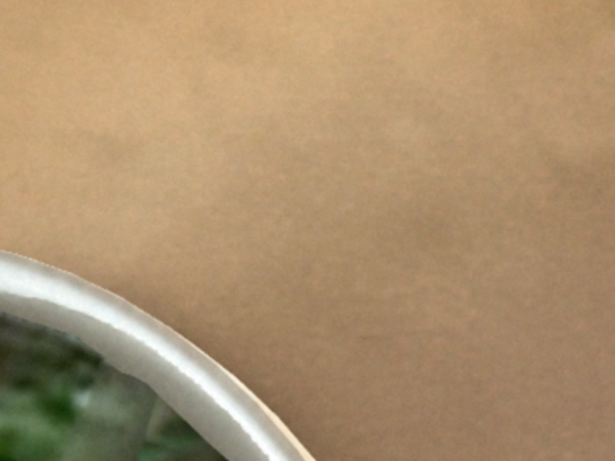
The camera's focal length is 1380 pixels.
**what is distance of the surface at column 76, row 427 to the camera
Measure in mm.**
It's about 169 mm away.

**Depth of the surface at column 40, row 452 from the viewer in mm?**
Its depth is about 169 mm.

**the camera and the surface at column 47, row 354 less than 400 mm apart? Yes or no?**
yes

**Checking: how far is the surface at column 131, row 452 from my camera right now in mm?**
I'd estimate 167 mm.

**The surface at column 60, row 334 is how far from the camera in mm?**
173 mm from the camera.

